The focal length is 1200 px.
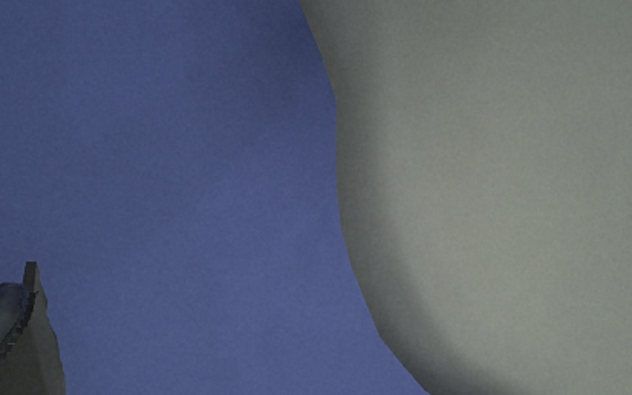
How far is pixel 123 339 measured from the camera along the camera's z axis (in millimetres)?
144

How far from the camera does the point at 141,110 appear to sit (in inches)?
4.91

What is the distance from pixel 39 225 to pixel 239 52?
0.031 metres

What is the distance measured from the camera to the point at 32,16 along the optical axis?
0.118m

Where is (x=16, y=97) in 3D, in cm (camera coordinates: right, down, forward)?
(-3.0, -1.0, 12.3)

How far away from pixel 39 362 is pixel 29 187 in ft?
0.146

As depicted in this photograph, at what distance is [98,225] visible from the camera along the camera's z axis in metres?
0.134

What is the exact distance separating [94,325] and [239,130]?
0.033 metres

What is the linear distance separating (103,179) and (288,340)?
32 mm

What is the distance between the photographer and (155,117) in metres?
0.125

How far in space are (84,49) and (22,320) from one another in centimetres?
4.1

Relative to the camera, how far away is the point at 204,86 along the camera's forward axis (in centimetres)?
12.3

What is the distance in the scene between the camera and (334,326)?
145 millimetres

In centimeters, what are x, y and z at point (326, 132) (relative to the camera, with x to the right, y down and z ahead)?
(0.1, -0.7, 12.7)

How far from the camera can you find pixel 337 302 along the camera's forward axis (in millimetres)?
142

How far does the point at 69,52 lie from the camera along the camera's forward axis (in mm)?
120

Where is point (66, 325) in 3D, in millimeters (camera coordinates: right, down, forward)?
(-29, 15, 142)
